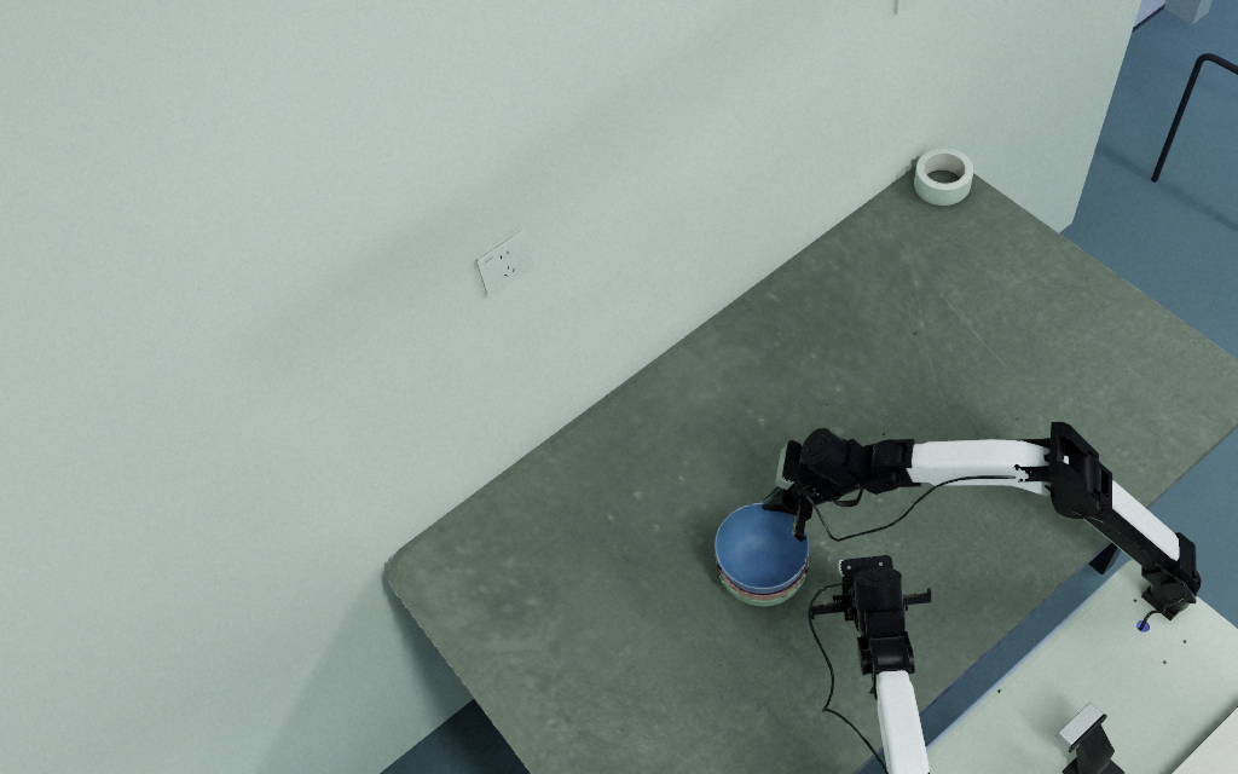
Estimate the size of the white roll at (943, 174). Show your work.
Physical size ≈ 11.6 cm
Edge pixels: (937, 205), (949, 149)
Size in the image = sqrt((949 - 937)^2 + (205 - 149)^2) = 57 px
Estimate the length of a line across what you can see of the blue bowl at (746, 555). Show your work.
Physical size ≈ 14.5 cm
Edge pixels: (717, 532), (803, 566)
Size in the image = sqrt((803 - 717)^2 + (566 - 532)^2) = 92 px
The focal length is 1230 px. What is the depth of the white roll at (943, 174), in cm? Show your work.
Depth = focal length * physical size / size in the image = 1230 * 11.6 / 57 = 250.3 cm
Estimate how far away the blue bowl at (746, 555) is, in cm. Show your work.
Depth = focal length * physical size / size in the image = 1230 * 14.5 / 92 = 193.9 cm
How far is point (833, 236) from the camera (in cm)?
237.7
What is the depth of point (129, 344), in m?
1.440
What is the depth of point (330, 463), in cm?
184.0
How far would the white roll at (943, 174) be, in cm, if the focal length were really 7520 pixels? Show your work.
Depth = focal length * physical size / size in the image = 7520 * 11.6 / 57 = 1530.4 cm
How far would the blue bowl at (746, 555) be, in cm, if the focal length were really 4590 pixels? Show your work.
Depth = focal length * physical size / size in the image = 4590 * 14.5 / 92 = 723.4 cm
